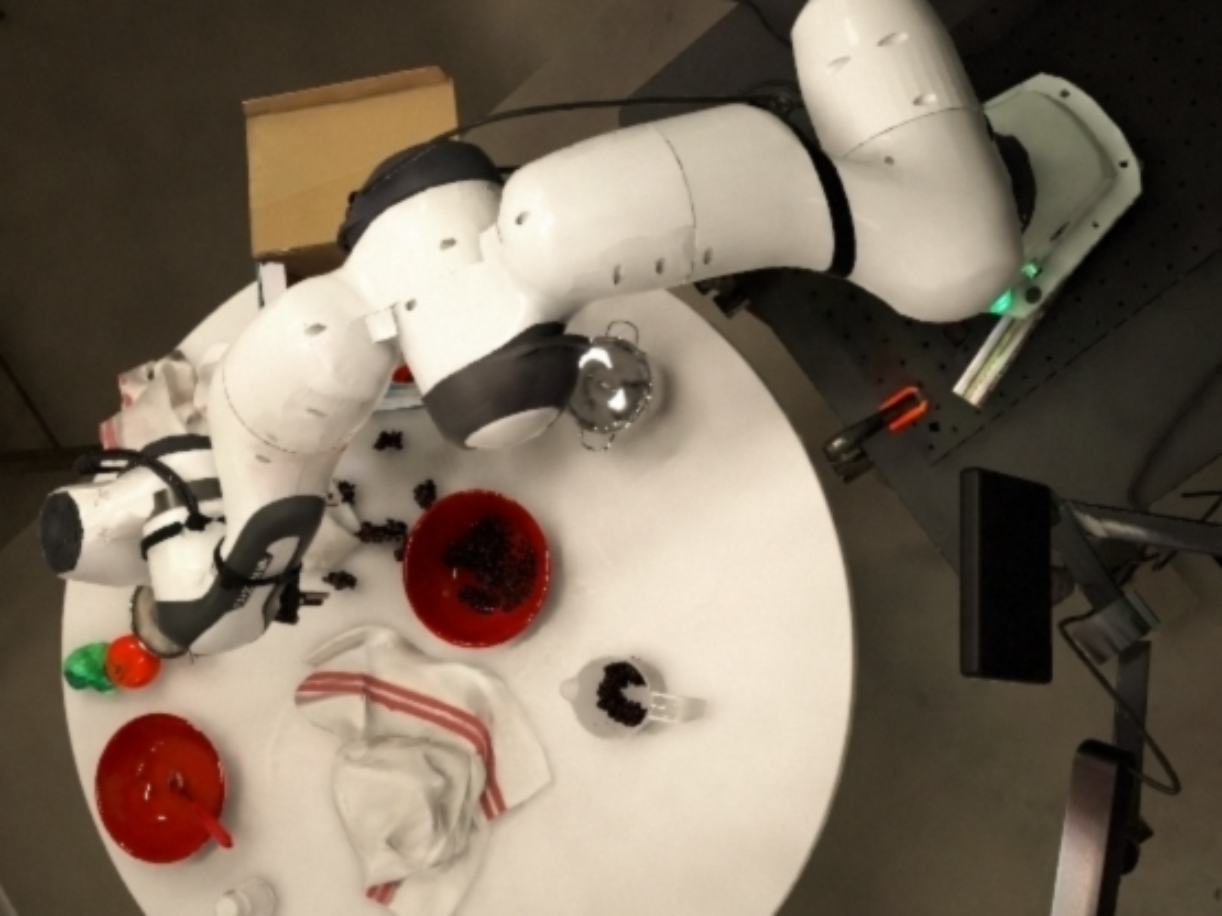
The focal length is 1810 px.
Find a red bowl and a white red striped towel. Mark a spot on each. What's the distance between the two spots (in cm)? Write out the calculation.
Red bowl: pixel (177, 747), depth: about 201.7 cm
White red striped towel: pixel (421, 813), depth: about 185.5 cm
Gap across the image: about 28.8 cm
Depth gap = 201.7 - 185.5 = 16.2 cm
Distance = sqrt(gap across the image^2 + depth gap^2) = sqrt(28.8^2 + 16.2^2) = 33.0 cm
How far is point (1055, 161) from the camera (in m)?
1.48
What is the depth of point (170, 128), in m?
2.93
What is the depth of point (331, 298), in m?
1.22
